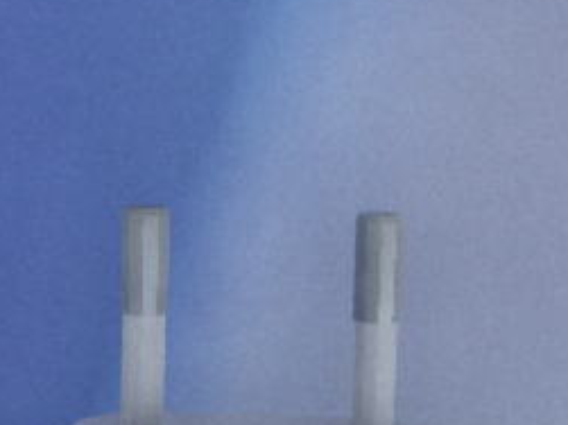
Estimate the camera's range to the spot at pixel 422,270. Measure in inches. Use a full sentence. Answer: The depth of the spot at pixel 422,270 is 6.0 in.
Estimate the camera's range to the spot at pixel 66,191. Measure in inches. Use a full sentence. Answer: The depth of the spot at pixel 66,191 is 5.3 in.
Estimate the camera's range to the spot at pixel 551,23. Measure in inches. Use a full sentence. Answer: The depth of the spot at pixel 551,23 is 6.0 in.
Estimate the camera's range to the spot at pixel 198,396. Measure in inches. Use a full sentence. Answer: The depth of the spot at pixel 198,396 is 5.7 in.
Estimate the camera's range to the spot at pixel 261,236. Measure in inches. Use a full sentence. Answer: The depth of the spot at pixel 261,236 is 5.6 in.
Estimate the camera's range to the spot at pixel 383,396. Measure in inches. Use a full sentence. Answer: The depth of the spot at pixel 383,396 is 3.9 in.
